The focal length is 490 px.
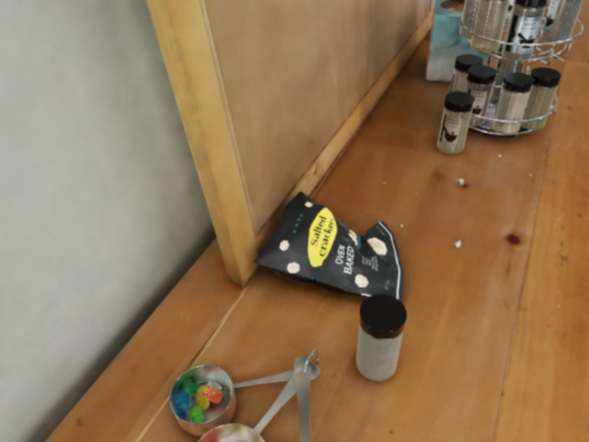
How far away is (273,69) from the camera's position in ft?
1.870

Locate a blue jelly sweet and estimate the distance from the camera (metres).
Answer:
(182, 399), 0.488 metres

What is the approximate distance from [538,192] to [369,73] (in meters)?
0.347

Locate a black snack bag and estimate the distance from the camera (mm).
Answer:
(340,260), 583 mm

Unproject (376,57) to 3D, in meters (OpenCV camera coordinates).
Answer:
(0.149, -0.295, 0.884)

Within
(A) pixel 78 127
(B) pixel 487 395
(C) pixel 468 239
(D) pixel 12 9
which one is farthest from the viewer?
(C) pixel 468 239

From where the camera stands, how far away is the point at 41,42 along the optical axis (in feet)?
1.312

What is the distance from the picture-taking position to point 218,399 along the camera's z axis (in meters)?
0.490

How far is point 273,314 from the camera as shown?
0.579 meters

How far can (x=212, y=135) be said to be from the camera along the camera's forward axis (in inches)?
19.12

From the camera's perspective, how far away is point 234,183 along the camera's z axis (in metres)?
0.540

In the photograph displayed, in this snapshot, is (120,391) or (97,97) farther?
(120,391)

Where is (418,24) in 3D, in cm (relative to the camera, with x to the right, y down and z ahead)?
(27.4, -43.5, 108.4)

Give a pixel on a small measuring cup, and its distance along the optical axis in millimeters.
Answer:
[213, 372], 506 millimeters

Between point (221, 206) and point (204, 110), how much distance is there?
109 mm

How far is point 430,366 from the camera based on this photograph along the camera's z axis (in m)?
0.521

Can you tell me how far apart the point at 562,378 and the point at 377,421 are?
19.9 centimetres

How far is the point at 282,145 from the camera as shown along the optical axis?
24.71 inches

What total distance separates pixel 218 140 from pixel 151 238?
180 millimetres

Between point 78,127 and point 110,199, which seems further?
point 110,199

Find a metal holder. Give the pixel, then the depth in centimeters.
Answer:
(486, 124), 85.0 centimeters

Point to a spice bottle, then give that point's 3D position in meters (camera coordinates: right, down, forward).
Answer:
(380, 354), at (0.083, 0.129, 0.475)
